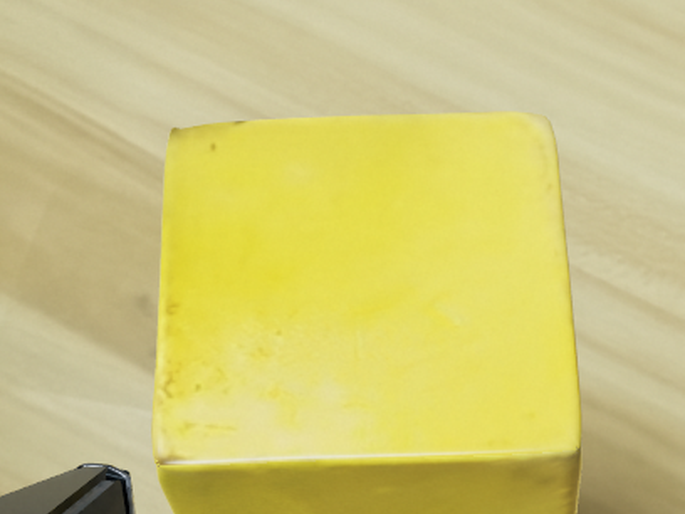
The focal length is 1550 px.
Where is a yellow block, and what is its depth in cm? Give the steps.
Pixel: (345, 427)
Edges: (156, 367), (577, 353)
Apparent span = √((577 - 156)² + (367 - 353)²) = 421 px
True span ≈ 3.8 cm
Distance = focal length × true span / apparent span = 1550 × 3.8 / 421 = 14.0 cm
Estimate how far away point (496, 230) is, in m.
0.148
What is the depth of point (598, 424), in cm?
27.1
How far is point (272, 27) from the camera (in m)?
0.313
